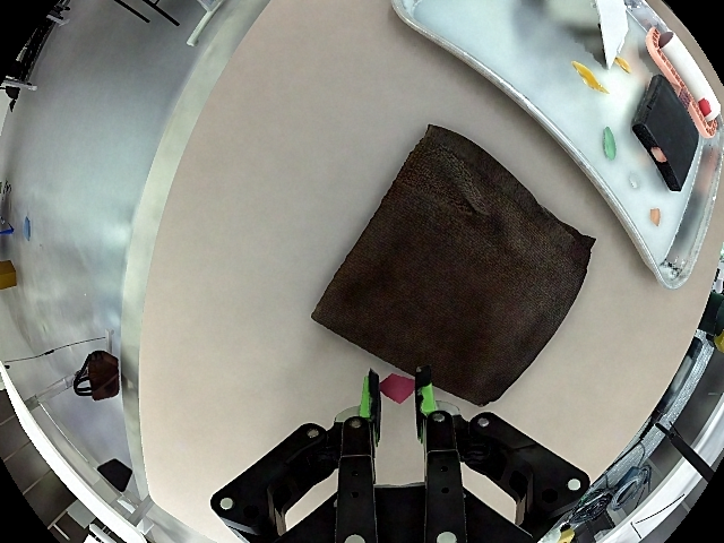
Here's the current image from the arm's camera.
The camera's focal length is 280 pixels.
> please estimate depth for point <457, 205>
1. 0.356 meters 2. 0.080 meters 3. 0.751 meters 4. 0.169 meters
4
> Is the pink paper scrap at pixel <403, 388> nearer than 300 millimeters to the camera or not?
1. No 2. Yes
2
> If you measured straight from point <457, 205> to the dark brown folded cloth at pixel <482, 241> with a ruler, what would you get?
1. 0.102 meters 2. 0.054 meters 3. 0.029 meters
3
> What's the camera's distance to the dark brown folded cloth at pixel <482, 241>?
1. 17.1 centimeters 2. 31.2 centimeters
1
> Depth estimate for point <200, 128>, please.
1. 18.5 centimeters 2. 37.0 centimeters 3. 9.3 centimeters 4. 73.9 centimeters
1
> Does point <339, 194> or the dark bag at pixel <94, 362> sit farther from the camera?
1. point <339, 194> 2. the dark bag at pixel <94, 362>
2
